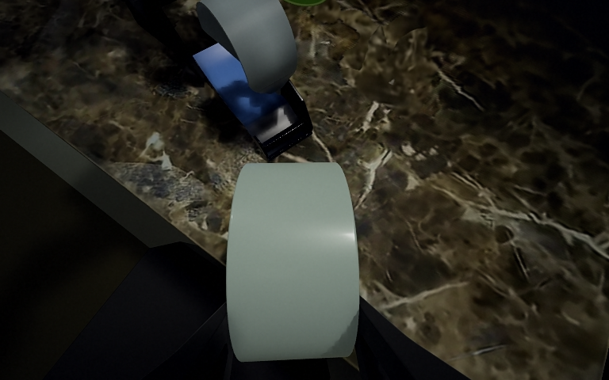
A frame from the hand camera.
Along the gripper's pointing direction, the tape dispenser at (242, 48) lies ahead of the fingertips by 0.101 m.
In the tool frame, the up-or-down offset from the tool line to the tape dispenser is 0.114 m up.
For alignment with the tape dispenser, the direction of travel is left.
